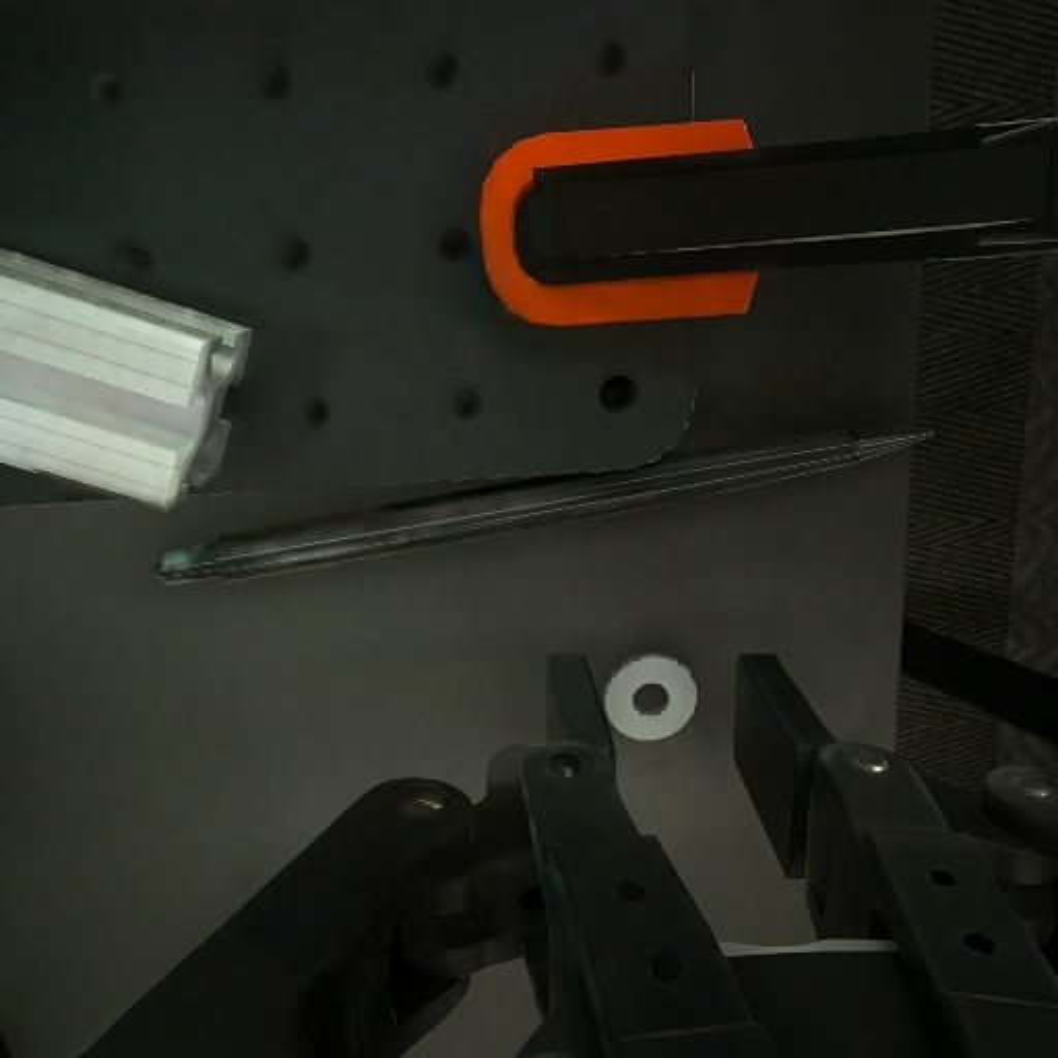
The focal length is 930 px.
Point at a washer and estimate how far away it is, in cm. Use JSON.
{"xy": [641, 668], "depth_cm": 18.0}
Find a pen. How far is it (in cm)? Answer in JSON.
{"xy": [344, 536], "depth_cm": 16.4}
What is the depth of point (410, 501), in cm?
16.7
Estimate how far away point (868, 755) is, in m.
0.12
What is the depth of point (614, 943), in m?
0.08
